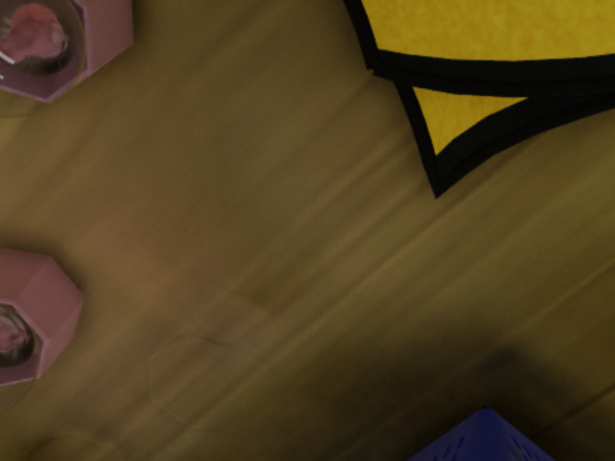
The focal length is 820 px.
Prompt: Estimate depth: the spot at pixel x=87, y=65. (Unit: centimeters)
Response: I'd say 25.7 centimeters.

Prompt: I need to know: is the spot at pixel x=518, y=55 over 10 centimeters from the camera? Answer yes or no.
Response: yes

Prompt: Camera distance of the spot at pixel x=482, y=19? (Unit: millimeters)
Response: It's roughly 254 millimeters from the lens.

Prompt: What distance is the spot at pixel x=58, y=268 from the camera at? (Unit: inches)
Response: It's about 13.1 inches away.

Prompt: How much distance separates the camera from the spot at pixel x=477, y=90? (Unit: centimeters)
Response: Its depth is about 26.4 centimeters.

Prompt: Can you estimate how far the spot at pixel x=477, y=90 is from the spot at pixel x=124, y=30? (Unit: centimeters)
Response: Looks like 11.8 centimeters.

